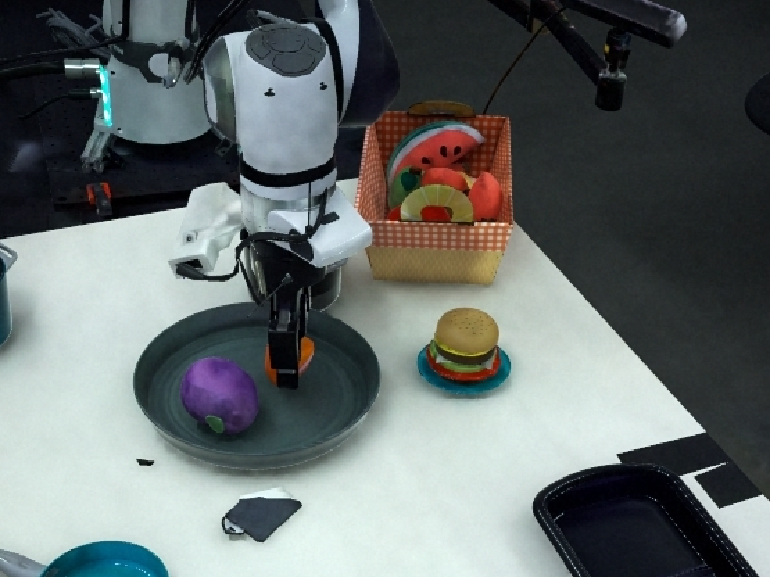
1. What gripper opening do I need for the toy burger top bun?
Just about 0.07 m.
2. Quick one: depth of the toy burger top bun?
I'd say 1.31 m.
